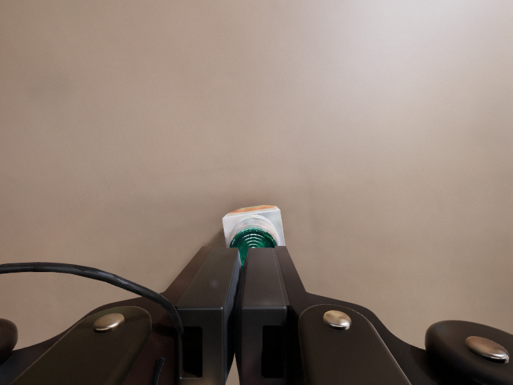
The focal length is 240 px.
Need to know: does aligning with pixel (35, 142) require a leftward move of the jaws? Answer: yes
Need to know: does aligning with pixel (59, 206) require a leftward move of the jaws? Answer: yes
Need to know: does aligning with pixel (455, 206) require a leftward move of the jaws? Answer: no
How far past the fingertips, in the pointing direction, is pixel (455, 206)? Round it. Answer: 10 cm
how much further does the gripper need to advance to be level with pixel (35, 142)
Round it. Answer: 10 cm
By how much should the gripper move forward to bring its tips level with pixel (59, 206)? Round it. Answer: 10 cm
